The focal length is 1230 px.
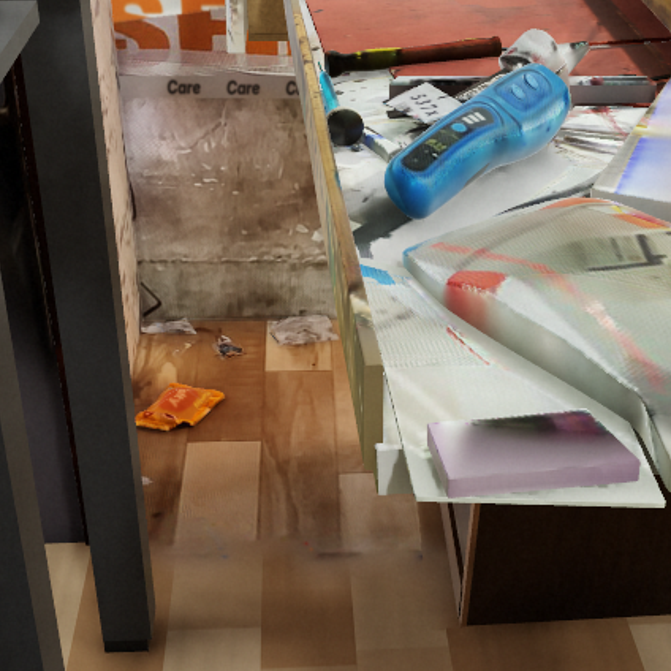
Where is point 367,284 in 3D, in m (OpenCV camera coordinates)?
(0.011, -0.018, 0.432)

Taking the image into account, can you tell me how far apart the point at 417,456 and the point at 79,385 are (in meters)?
0.85

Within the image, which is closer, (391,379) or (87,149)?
(391,379)

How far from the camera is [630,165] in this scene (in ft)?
1.60

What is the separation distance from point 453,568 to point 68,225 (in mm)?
596

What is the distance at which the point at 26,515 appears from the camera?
0.73 metres

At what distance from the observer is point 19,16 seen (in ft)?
2.23

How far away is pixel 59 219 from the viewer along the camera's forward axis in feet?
3.50

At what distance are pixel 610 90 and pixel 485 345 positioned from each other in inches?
9.77

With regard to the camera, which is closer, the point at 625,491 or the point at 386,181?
the point at 625,491

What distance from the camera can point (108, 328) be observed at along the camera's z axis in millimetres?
1118

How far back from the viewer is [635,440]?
33.9 cm

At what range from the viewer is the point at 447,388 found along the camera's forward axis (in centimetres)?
36.8

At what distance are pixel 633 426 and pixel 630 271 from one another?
0.238 ft

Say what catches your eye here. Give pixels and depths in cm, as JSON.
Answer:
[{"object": "translucent package", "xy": [578, 306], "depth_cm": 37.6}, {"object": "small purple box", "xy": [545, 462], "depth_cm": 31.9}, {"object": "black yellow screwdriver", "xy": [341, 62], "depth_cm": 64.6}, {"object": "orange snack packet", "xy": [182, 399], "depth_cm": 170.3}]

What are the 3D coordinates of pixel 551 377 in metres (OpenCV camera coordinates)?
(0.066, 0.013, 0.371)

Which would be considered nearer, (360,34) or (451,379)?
(451,379)

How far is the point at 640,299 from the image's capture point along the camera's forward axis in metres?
0.38
